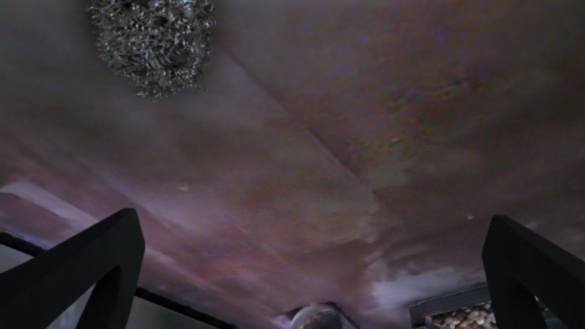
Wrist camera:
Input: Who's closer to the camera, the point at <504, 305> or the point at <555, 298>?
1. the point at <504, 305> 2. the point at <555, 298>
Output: 2
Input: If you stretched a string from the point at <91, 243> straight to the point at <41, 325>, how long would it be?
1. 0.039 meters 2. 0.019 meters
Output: 2
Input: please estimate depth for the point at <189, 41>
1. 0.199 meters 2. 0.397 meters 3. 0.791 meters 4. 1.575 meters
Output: 1
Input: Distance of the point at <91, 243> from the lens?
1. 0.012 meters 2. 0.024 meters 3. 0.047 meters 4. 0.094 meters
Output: 4
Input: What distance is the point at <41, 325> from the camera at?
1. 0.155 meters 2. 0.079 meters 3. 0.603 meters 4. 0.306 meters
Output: 2
